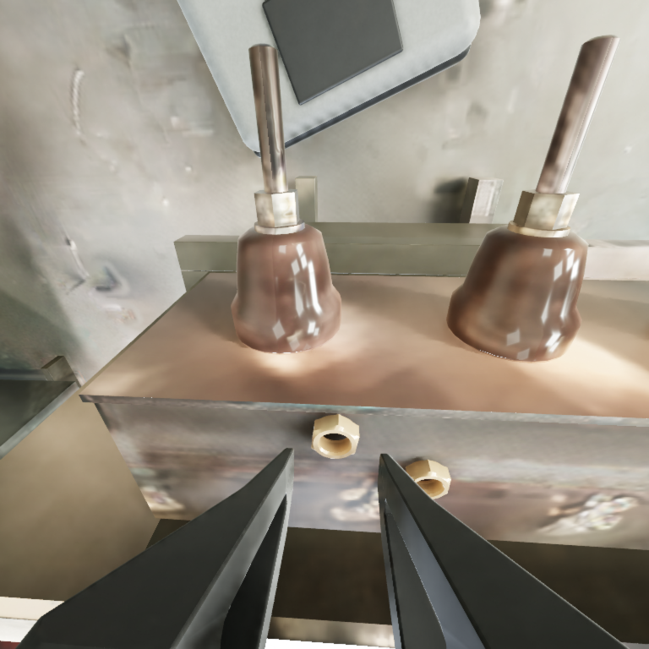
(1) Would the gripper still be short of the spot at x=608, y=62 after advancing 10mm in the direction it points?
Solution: Yes
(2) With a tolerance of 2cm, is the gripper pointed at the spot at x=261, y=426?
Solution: No
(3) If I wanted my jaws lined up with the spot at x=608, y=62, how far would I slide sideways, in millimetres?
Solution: 84mm to the right
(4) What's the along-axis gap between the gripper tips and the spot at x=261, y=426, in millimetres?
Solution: 11mm
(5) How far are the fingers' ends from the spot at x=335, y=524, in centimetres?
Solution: 7cm
